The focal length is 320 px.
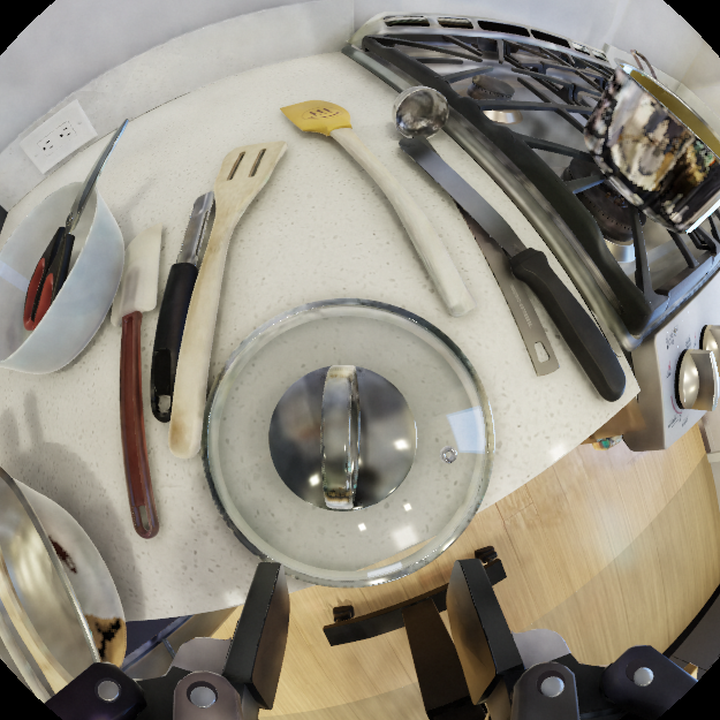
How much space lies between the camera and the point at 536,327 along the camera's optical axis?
207mm

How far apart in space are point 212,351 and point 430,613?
0.91 metres

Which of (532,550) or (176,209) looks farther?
(532,550)

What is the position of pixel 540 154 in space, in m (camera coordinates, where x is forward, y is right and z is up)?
(0.321, 0.240, 0.271)

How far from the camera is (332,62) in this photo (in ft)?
1.13

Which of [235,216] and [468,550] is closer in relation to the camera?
[235,216]

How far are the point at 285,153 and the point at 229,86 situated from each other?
0.791ft

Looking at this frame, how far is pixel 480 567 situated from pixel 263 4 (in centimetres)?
63.1

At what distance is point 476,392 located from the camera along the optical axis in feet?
0.60

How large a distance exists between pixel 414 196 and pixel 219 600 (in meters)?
0.34

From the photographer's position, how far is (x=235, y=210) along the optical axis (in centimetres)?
21.8

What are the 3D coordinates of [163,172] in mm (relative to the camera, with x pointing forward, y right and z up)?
(266, -216, 205)

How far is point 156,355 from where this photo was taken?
0.18 meters

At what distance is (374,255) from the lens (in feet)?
0.74

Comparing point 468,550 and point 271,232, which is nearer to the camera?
point 271,232

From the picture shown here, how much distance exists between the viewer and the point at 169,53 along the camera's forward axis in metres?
0.25

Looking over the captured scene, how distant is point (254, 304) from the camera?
214 mm
